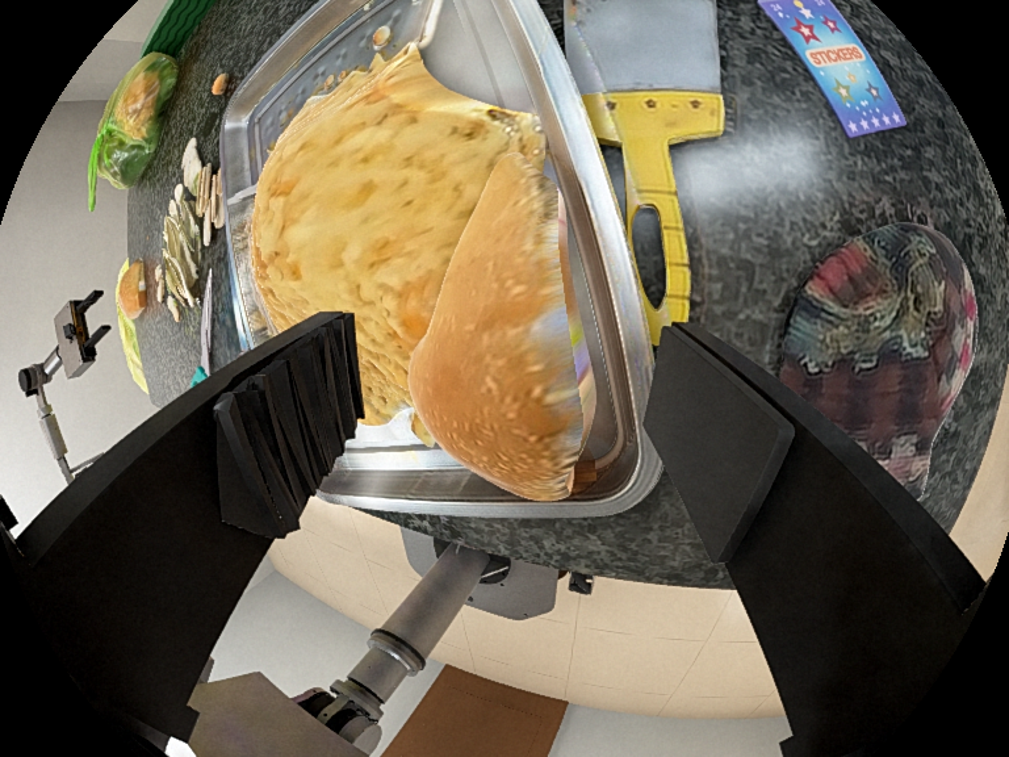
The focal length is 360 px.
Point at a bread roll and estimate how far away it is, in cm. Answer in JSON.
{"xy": [506, 274], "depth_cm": 11.8}
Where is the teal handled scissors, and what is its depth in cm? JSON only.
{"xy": [208, 301], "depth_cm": 30.6}
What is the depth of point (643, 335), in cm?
13.8
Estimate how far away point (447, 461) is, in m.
0.223
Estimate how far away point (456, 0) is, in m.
0.132
